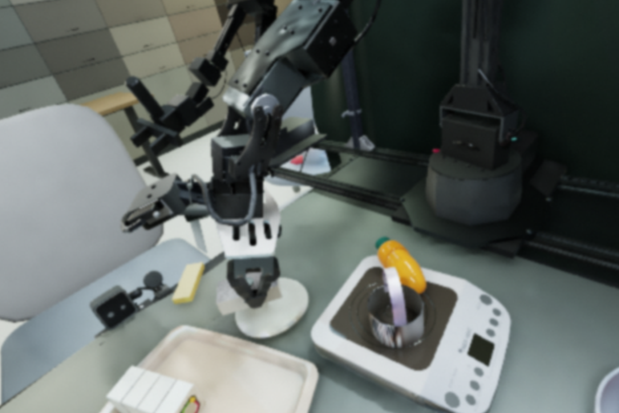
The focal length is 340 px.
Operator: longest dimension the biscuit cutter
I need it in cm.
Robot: 8.2cm
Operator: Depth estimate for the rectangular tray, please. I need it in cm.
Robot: 35.1cm
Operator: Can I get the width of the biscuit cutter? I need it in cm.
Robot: 5.7cm
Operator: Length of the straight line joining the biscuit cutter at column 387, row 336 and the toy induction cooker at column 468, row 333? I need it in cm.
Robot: 8.5cm
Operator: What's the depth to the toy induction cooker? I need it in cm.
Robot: 34.2cm
